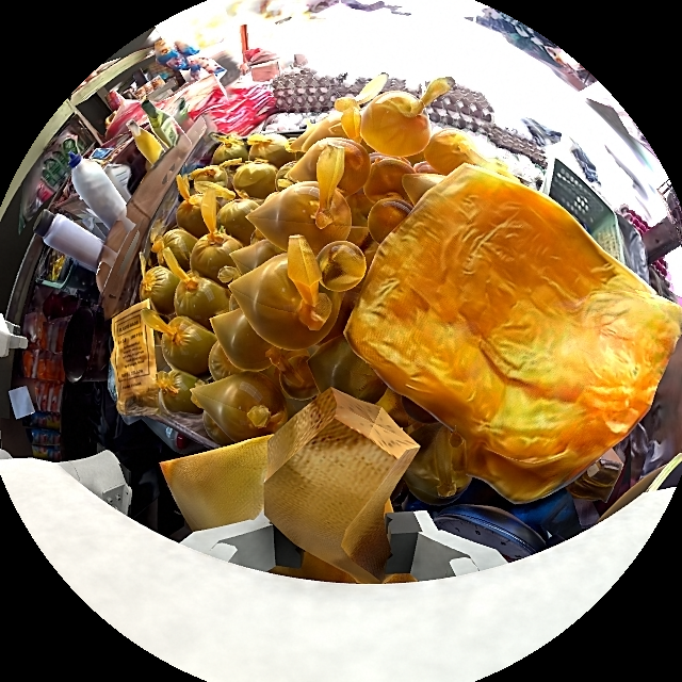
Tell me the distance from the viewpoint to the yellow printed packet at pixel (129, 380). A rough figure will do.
41cm
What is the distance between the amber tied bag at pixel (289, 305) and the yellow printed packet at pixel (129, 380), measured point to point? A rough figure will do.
45cm
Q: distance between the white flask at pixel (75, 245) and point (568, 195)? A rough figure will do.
115cm
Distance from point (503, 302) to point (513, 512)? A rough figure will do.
27cm
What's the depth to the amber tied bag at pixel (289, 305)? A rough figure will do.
27cm
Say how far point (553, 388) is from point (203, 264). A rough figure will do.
64cm
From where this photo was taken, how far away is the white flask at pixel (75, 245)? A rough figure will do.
29cm
